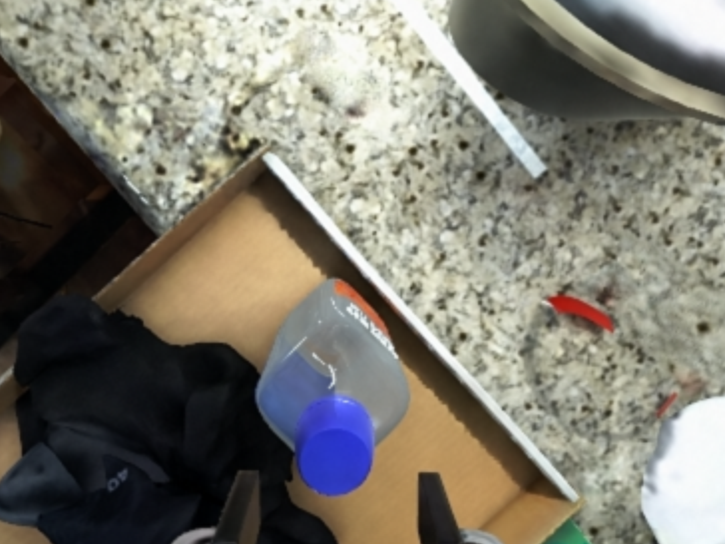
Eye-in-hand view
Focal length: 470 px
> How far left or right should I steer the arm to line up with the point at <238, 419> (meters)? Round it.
It comes to 0.07 m to the left.
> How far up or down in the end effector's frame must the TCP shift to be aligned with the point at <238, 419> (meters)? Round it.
The up/down move of the end effector in its own frame that lines it up with the point at <238, 419> is 0.04 m down.
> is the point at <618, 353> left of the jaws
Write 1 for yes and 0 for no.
0
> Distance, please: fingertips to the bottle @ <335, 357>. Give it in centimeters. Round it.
About 5 cm from the bottle @ <335, 357>.
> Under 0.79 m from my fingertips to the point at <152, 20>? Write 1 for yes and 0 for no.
1
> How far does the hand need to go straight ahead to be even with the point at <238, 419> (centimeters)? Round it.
Close to 15 cm.
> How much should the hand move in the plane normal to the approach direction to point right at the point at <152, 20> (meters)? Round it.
Move the gripper 0.13 m to the left and 0.23 m up.
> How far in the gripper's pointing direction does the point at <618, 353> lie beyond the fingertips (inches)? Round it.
The point at <618, 353>: 7 in.
